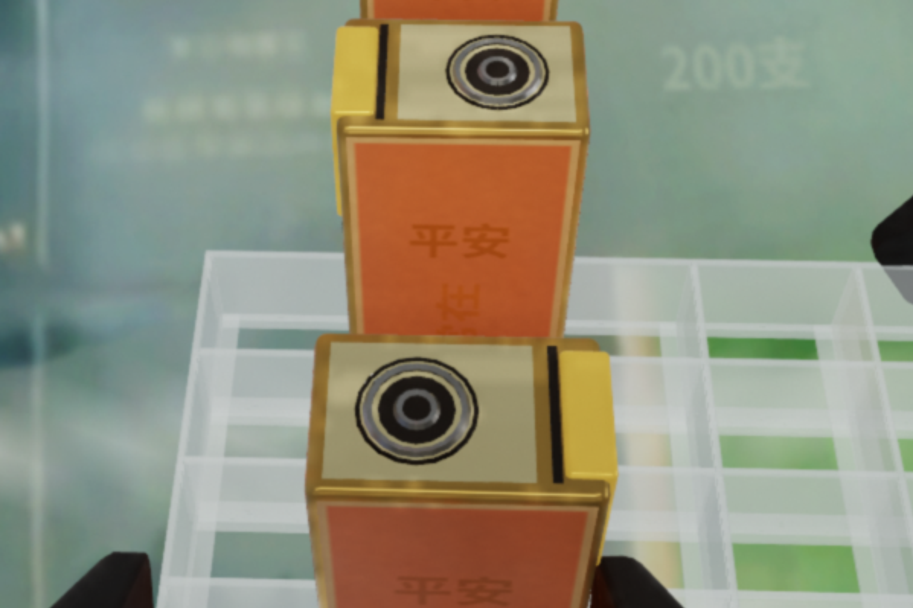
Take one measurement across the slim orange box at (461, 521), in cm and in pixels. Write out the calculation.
Physical span: about 1.7 cm
Edges: (308, 521), (609, 521)
Span in the image = 609 - 308 = 301 px
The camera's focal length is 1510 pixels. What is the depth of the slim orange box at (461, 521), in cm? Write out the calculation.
Depth = focal length * physical span / span in the image = 1510 * 1.7 / 301 = 8.5 cm
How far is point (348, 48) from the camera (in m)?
0.107
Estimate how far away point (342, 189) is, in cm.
10.8
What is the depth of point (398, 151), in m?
0.104
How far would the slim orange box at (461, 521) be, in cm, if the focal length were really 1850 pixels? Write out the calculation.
Depth = focal length * physical span / span in the image = 1850 * 1.7 / 301 = 10.4 cm
